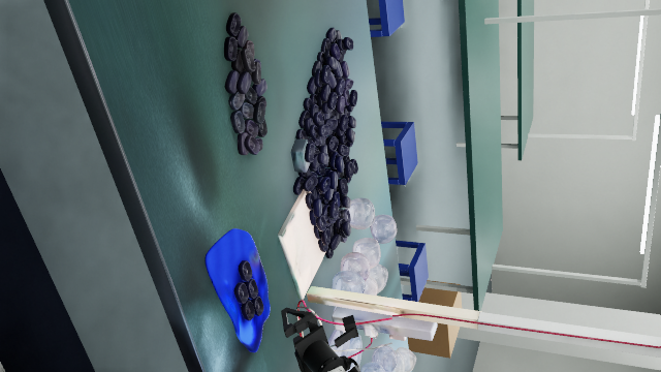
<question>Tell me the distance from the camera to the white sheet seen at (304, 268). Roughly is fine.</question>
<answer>Approx. 160 cm.</answer>
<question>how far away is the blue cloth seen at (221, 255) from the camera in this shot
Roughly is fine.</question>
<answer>Approx. 125 cm.</answer>
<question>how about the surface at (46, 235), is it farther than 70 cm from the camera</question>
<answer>Yes.</answer>
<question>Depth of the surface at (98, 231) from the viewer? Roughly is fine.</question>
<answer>Approx. 195 cm.</answer>
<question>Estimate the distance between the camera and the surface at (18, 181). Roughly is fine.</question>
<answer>Approx. 166 cm.</answer>
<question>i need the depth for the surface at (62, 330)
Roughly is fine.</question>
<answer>Approx. 183 cm.</answer>
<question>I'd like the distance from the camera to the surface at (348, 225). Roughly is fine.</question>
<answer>Approx. 174 cm.</answer>
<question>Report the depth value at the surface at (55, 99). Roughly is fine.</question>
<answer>Approx. 176 cm.</answer>
